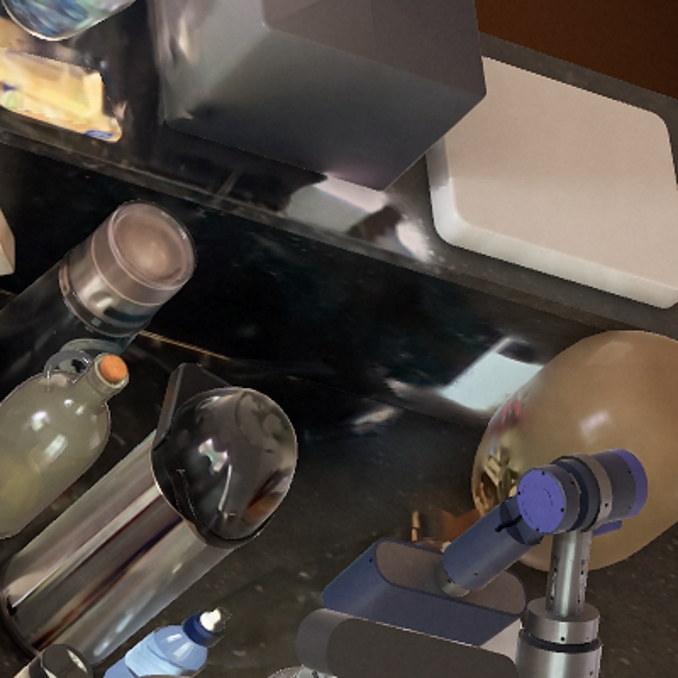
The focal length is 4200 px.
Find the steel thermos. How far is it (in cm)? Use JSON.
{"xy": [72, 585], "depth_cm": 370.8}
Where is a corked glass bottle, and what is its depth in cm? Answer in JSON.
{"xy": [66, 404], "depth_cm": 371.5}
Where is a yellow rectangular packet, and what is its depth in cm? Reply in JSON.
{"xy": [33, 90], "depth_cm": 379.0}
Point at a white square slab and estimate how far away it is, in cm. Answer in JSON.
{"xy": [605, 180], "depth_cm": 413.2}
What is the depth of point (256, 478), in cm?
356.9
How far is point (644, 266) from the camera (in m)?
4.098
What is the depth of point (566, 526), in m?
3.482
